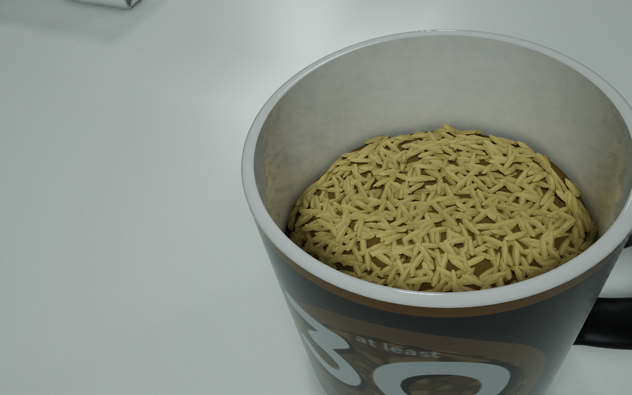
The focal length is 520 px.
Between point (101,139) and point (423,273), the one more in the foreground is point (423,273).
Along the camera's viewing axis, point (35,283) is 223 millimeters out.
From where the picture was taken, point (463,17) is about 311 millimeters away.
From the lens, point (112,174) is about 263 millimeters away.
